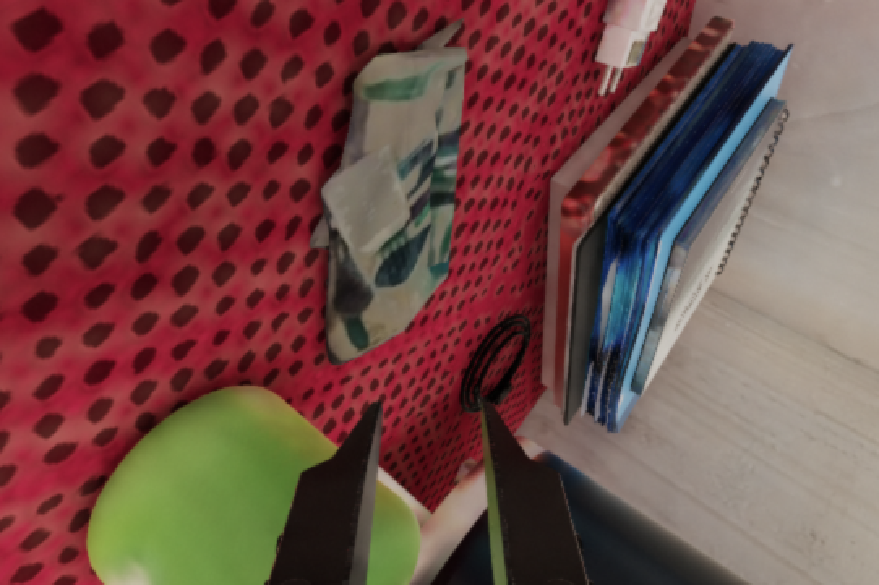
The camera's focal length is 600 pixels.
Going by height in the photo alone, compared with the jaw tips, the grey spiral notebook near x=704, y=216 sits higher.
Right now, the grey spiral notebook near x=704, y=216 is 31.0 centimeters from the gripper tips.
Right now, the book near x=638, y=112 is 31.9 centimeters from the gripper tips.
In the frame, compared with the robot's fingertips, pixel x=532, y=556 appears lower.
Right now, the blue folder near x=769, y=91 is 41.9 centimeters from the gripper tips.
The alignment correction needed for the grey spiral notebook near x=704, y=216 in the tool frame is 18.0 centimeters to the right and 3.2 centimeters down.
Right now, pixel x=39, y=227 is 10.6 centimeters from the gripper tips.
